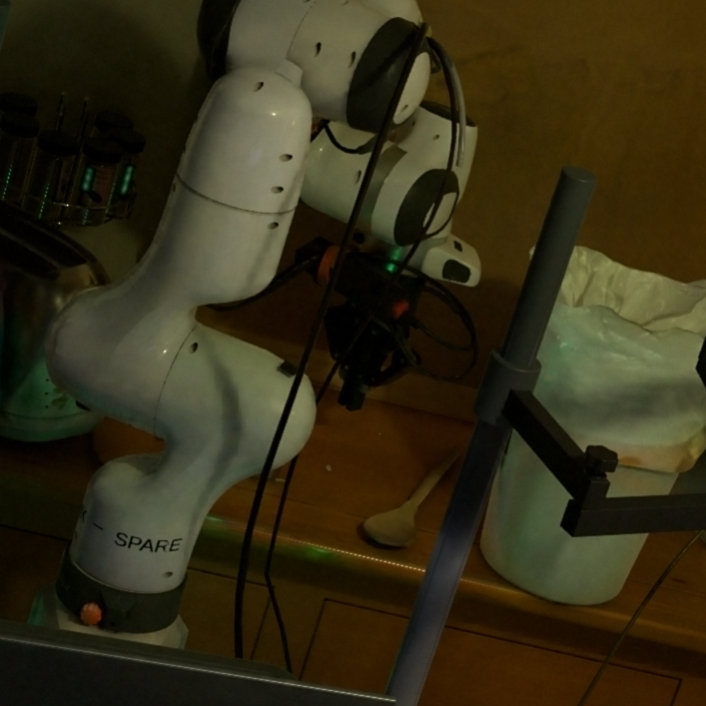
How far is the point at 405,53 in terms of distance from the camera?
2462mm

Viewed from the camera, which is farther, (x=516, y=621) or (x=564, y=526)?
(x=516, y=621)

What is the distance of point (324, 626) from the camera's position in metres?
3.007

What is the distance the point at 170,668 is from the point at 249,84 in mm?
627

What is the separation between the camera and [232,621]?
2.998 meters

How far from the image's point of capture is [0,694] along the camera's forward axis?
6.601ft

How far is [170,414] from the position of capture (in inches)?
99.31

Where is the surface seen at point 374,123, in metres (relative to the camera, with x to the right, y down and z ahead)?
(0.019, -0.202, 2.480)

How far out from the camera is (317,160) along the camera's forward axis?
112.94 inches

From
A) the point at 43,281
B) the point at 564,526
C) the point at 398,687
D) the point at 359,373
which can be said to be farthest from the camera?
the point at 359,373

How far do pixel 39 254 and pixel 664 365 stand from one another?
649 millimetres

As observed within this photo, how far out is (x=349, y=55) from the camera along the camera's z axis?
8.075 feet

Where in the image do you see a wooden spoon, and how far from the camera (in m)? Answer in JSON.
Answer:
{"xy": [378, 528], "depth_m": 2.943}

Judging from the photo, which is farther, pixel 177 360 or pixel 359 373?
pixel 359 373

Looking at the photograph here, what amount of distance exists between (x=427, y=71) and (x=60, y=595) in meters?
0.595

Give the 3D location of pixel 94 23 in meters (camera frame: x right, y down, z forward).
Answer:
(-0.291, -0.371, 3.176)

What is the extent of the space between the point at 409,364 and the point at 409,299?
0.233ft

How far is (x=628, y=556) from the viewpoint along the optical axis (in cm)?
292.9
